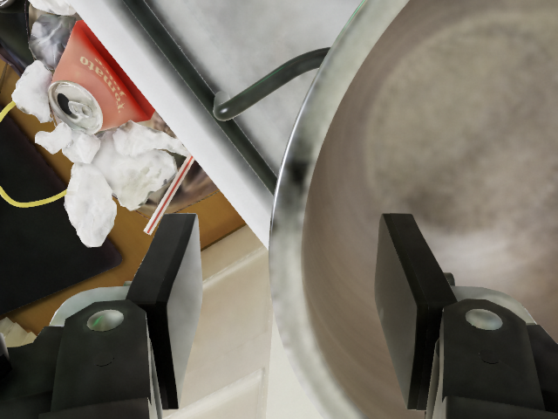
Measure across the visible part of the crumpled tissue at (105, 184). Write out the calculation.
Real size ≈ 11.8 cm
Edges: (69, 218), (162, 131)
Size in pixels = √((162 − 69)² + (218 − 131)²) = 127 px
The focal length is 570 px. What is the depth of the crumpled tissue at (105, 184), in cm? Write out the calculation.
Depth = focal length × real size / size in pixels = 570 × 11.8 / 127 = 53.0 cm
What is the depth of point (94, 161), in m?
0.52
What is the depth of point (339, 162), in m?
0.21
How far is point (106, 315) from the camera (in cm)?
8.1
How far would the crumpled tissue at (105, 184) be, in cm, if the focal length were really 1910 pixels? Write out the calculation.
Depth = focal length × real size / size in pixels = 1910 × 11.8 / 127 = 177.5 cm
